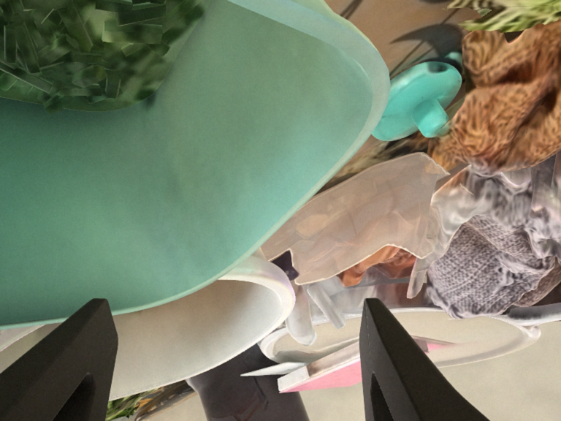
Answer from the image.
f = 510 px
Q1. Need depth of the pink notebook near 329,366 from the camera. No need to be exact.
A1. Looks like 56 cm.

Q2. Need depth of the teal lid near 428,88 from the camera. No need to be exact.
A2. Looks like 31 cm.

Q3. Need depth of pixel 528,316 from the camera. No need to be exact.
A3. Looks like 44 cm.

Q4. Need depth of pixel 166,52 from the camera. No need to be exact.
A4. Looks like 16 cm.

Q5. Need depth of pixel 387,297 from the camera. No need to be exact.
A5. Looks like 44 cm.

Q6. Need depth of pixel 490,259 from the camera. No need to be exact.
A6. Looks like 38 cm.

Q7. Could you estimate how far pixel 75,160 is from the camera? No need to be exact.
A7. 17 cm from the camera.

